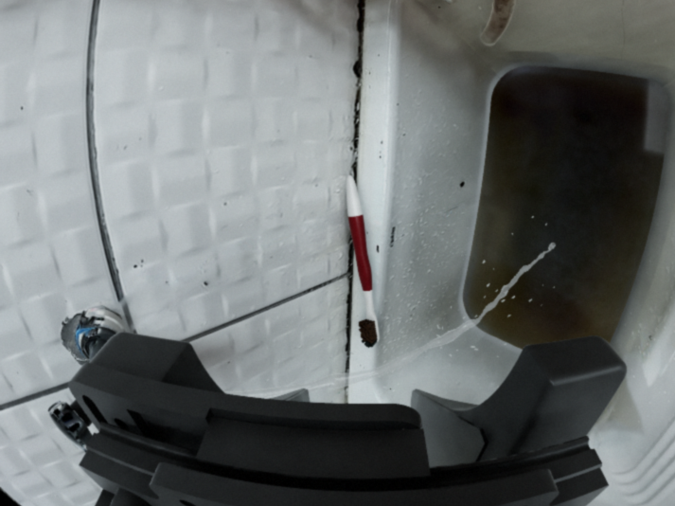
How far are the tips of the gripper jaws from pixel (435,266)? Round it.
26 cm
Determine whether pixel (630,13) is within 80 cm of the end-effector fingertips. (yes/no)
yes
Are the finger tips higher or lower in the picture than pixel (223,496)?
higher
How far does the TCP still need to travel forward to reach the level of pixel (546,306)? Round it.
21 cm
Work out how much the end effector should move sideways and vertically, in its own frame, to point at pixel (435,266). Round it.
right by 9 cm and down by 5 cm
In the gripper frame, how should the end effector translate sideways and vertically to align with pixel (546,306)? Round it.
right by 25 cm and down by 10 cm
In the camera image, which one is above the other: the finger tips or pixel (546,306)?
pixel (546,306)
